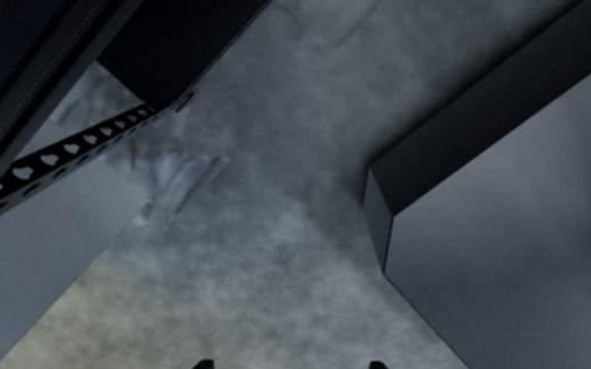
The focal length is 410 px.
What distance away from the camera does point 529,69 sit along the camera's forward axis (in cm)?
56.5

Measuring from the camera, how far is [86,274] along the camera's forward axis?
0.853 meters

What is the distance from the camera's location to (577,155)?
19.13 inches

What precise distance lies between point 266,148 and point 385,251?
1.023 feet

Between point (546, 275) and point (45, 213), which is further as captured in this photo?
point (45, 213)

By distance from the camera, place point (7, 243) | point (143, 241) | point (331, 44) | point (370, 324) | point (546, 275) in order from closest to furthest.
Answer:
point (7, 243), point (546, 275), point (331, 44), point (143, 241), point (370, 324)

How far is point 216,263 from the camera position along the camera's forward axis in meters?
0.837

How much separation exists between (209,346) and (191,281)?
17.2cm

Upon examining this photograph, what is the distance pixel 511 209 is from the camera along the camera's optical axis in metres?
0.513

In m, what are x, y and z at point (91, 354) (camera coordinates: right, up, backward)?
(-0.454, -0.380, -0.926)

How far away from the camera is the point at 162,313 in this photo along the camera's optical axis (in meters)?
0.882

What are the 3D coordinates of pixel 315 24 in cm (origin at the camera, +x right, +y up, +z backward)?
(3.3, 26.1, -67.5)

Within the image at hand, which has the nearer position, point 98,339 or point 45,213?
point 45,213

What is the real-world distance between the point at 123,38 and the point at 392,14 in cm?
41.3

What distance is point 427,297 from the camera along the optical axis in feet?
1.841

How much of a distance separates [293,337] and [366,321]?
163 mm

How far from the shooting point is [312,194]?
2.555 feet
